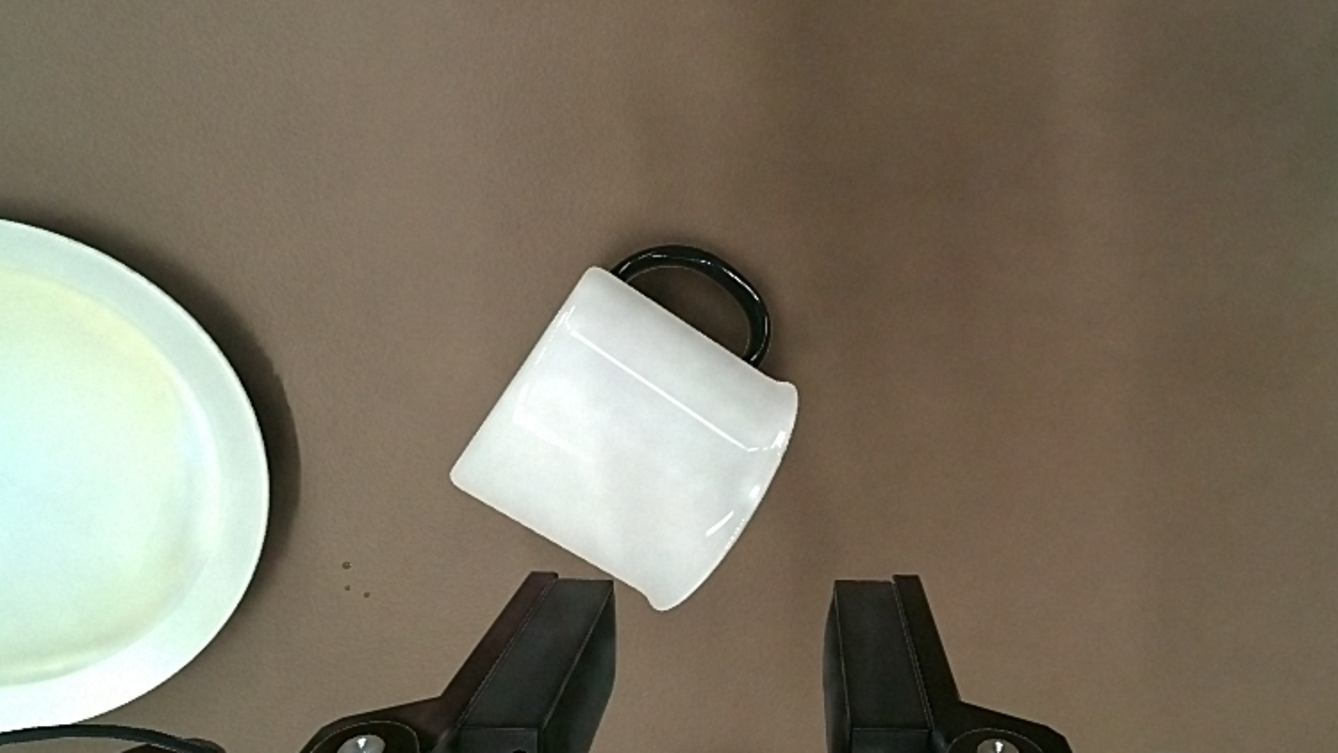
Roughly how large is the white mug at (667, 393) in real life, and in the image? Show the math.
Actual span ≈ 11.9 cm
Endpoints: (565, 547), (745, 277)
Apparent span = √((745 - 565)² + (547 - 277)²) = 324 px
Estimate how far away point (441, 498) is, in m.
0.369
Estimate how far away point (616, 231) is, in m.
0.362
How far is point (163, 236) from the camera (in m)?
0.336
